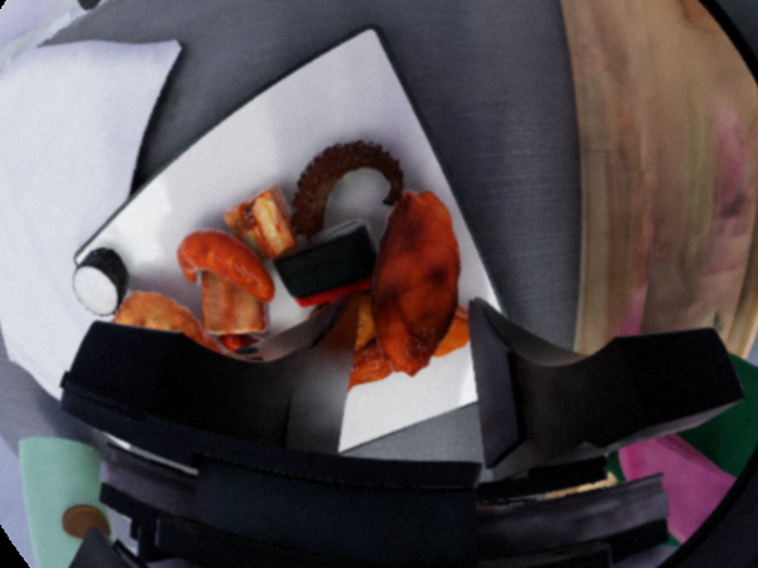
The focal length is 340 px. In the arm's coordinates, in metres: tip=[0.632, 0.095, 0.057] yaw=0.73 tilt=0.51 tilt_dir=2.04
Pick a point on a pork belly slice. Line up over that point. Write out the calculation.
Pork belly slice: at (264, 211)
Where the gripper would land: (408, 280)
Error right in the picture ≈ -0.065 m
Error up in the picture ≈ 0.038 m
Picture right, in the arm's axes = (cos(yaw), sin(yaw)) = (cos(0.73), sin(0.73)) = (0.745, 0.667)
Picture up, in the arm's axes = (-sin(yaw), cos(yaw)) = (-0.667, 0.745)
Move = error right · picture right + error up · picture up = -0.065 · (0.745, 0.667) + 0.038 · (-0.667, 0.745) = (-0.074, -0.015) m
Target = tip + move = (0.632, 0.095) + (-0.074, -0.015) = (0.558, 0.080) m
Length of the move = √((-0.074)² + (-0.015)²) = 0.076 m
Lined up to begin with (within 0.02 m)? 0.076 ≥ 0.02, so no
